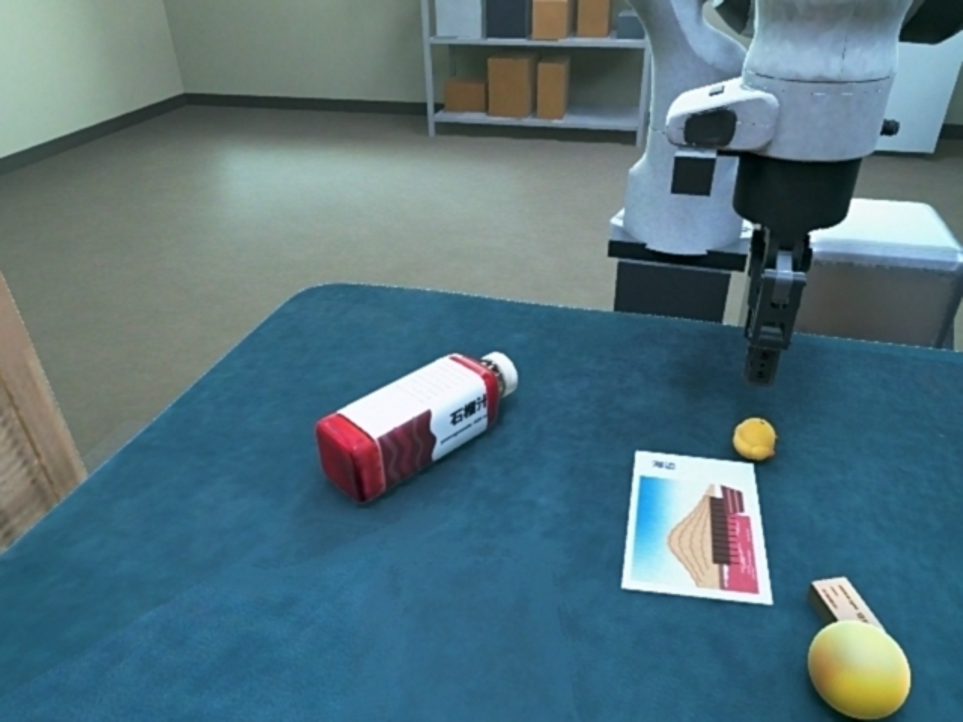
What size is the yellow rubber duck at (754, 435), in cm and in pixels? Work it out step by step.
Actual size ≈ 3.3 cm
Edges: (752, 458), (757, 418)
Size in the image = √((757 − 752)² + (458 − 418)²) = 40 px
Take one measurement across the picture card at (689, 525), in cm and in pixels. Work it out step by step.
Actual size ≈ 9.4 cm
Edges: (629, 519), (762, 534)
Size in the image = √((762 − 629)² + (534 − 519)²) = 134 px
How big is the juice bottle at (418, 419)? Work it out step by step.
Actual size ≈ 17.3 cm
Edges: (323, 472), (502, 374)
Size in the image = √((502 − 323)² + (472 − 374)²) = 204 px
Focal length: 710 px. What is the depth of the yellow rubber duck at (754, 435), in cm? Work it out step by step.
Depth = focal length × actual size ÷ size in the image = 710 × 3.3 ÷ 40 = 58.6 cm
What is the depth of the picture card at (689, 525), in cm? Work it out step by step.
Depth = focal length × actual size ÷ size in the image = 710 × 9.4 ÷ 134 = 49.8 cm
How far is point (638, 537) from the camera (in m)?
0.510
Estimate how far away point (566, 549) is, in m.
0.505
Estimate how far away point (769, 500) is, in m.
0.542
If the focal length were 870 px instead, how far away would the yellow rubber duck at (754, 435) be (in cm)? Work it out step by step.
Depth = focal length × actual size ÷ size in the image = 870 × 3.3 ÷ 40 = 71.8 cm
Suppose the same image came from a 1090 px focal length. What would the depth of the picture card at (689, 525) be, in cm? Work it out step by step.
Depth = focal length × actual size ÷ size in the image = 1090 × 9.4 ÷ 134 = 76.5 cm
